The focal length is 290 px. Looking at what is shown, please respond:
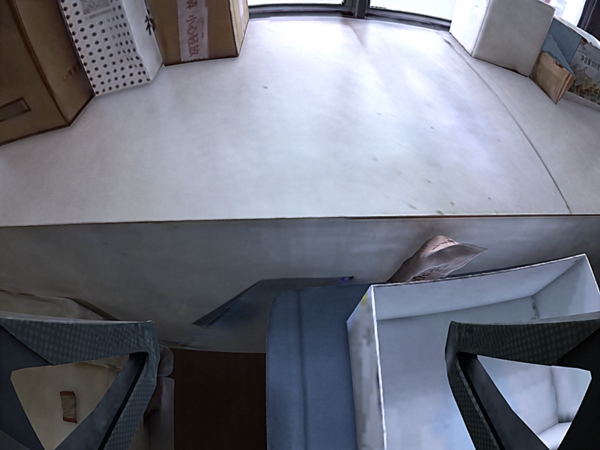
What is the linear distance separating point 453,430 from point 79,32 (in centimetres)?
70.7

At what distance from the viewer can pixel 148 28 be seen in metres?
0.345

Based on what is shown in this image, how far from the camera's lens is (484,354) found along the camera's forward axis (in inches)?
2.39

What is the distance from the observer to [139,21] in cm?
31.5

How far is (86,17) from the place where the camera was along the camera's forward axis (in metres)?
0.257

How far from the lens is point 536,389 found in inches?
9.94

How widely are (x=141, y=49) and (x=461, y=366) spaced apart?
0.492 meters

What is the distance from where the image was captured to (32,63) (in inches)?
9.11

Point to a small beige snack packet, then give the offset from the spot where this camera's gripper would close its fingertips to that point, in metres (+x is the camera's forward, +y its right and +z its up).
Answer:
[68,415], offset (0.334, -0.528, -0.396)

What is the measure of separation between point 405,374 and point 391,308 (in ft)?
0.283

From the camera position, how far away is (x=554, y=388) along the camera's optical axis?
248 mm

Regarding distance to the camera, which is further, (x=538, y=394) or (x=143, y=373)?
(x=538, y=394)

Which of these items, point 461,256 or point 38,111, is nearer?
point 461,256

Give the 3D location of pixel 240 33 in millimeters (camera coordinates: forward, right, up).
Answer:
(416, -101, 325)

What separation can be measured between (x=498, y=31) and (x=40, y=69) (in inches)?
30.23

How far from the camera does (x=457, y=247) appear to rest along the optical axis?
23.4 cm

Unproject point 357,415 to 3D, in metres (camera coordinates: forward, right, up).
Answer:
(0.251, 0.058, -0.193)

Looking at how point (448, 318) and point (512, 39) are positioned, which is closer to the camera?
point (448, 318)
